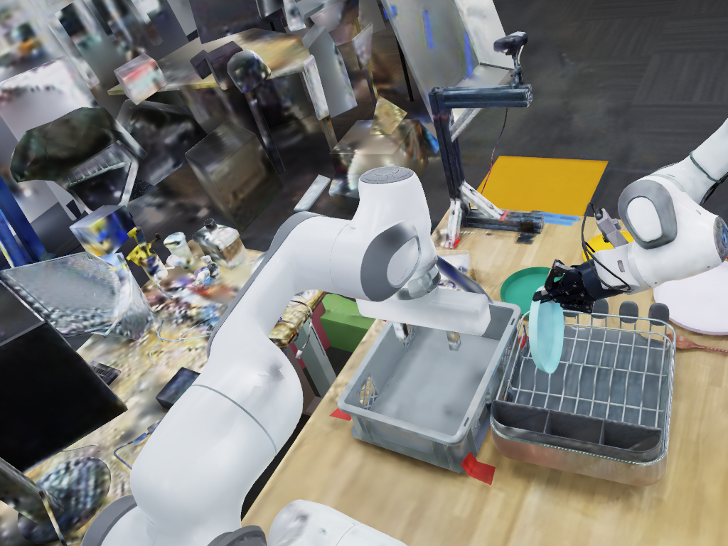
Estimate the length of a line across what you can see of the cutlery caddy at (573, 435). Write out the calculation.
Physical size ~ 6.5 cm
Edges: (571, 449), (578, 413)
Apparent size = sqrt((578 - 571)**2 + (449 - 413)**2) = 37 px
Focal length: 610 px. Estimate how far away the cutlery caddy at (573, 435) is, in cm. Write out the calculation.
Distance = focal length * physical size / apparent size = 610 * 6.5 / 37 = 107.2 cm
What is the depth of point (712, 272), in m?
1.500
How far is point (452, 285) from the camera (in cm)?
168.4
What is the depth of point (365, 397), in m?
1.425
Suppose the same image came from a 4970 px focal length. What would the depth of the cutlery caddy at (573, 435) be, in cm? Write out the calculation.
Distance = focal length * physical size / apparent size = 4970 * 6.5 / 37 = 873.1 cm
